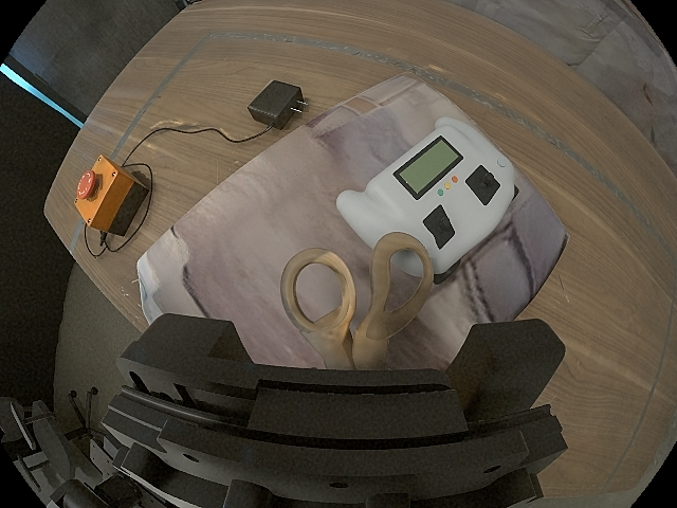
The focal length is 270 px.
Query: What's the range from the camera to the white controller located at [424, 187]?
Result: 18.3 cm
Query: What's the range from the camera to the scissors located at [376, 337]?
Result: 14.4 cm
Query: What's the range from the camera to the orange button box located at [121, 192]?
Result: 24.0 cm
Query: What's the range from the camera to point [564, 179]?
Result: 25.7 cm
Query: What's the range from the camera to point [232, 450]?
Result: 2.4 cm
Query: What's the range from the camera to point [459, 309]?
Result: 22.0 cm
